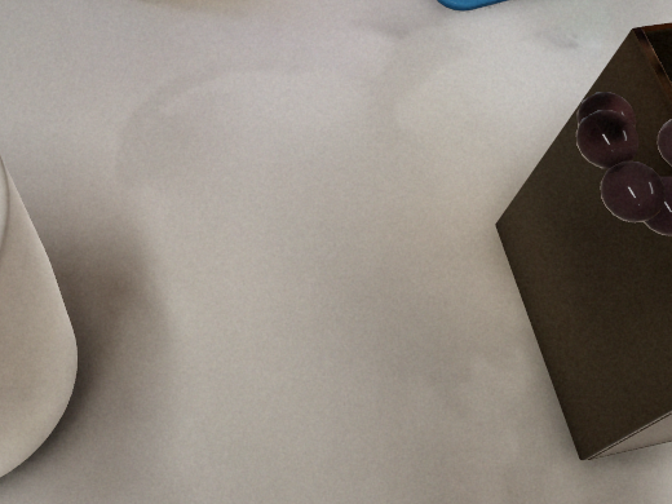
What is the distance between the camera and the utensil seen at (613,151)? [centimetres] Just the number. 14.5
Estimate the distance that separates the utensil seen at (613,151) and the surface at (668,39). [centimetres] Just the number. 6.2
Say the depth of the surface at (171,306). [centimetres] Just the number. 24.4
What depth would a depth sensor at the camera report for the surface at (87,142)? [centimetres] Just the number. 27.1
